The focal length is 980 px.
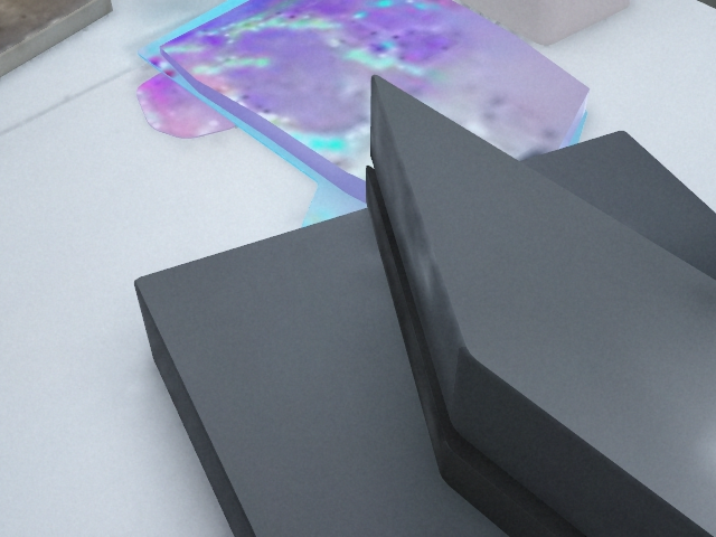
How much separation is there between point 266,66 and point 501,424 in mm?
623

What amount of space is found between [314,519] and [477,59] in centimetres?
61.4

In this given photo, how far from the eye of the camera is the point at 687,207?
0.802 m

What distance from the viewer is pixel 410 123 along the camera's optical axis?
0.686 meters

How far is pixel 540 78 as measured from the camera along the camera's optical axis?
1.036 meters

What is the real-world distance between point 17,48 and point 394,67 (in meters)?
0.425

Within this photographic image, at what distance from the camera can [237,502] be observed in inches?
24.49

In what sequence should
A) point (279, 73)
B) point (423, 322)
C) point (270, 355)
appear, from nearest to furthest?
1. point (423, 322)
2. point (270, 355)
3. point (279, 73)

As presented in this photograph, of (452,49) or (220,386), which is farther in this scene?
(452,49)

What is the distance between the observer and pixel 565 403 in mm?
526

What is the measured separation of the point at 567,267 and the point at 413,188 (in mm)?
116

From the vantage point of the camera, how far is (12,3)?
115.0 centimetres

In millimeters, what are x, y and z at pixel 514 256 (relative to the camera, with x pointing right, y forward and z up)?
(96, 599, 7)

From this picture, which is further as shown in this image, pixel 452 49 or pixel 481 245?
pixel 452 49

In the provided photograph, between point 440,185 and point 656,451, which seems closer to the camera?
point 656,451

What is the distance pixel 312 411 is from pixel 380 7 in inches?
24.93

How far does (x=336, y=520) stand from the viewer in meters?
0.611

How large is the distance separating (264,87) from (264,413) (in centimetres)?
47.5

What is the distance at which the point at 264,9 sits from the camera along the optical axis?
3.813ft

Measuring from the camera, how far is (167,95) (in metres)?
1.068

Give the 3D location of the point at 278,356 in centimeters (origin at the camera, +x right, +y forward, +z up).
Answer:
(-5.7, 69.9, -6.3)

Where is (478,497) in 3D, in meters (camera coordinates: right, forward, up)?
(0.075, 0.605, -0.142)

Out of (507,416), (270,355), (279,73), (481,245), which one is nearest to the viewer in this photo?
(507,416)
